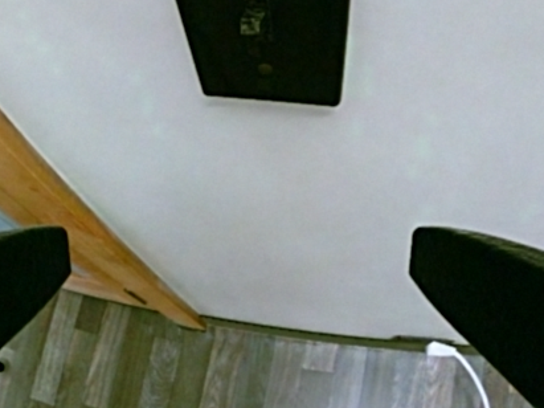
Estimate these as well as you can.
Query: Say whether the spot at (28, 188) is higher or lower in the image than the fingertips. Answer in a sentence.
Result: The spot at (28, 188) is higher in the image.
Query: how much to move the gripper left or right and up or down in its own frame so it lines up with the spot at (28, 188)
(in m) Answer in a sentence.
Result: In the tool frame, pointing the fingers straight at the spot at (28, 188) calls for a shift of 0.182 m to the left and 0.038 m down.
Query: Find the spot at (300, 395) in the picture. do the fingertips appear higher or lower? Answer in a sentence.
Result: The fingertips are higher in the picture.
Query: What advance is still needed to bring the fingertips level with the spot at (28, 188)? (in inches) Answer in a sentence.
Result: The remaining forward travel before the fingers are even with the spot at (28, 188) is 10.4 in.
